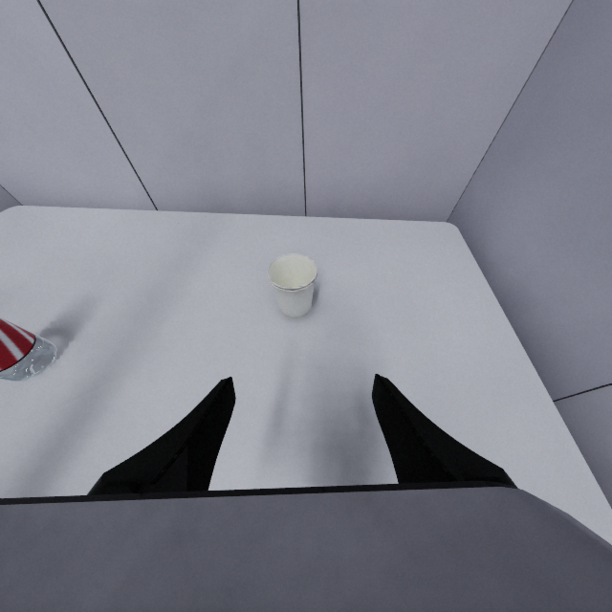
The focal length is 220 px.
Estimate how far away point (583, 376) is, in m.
0.27
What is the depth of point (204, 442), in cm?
10.3
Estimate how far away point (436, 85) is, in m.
0.39
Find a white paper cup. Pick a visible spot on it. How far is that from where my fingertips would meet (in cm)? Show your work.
Where the fingertips would meet: at (304, 388), depth ≈ 14.0 cm
White paper cup: at (286, 280), depth ≈ 36.9 cm
Ahead = object depth - fingertip depth = 36.9 - 14.0 = 22.9 cm
Right of the fingertips ≈ -3.2 cm
Down from the fingertips ≈ -9.5 cm
Straight-line distance = sqrt(ahead^2 + right^2 + down^2) = sqrt(22.9^2 + (-3.2)^2 + (-9.5)^2) = 25.0 cm
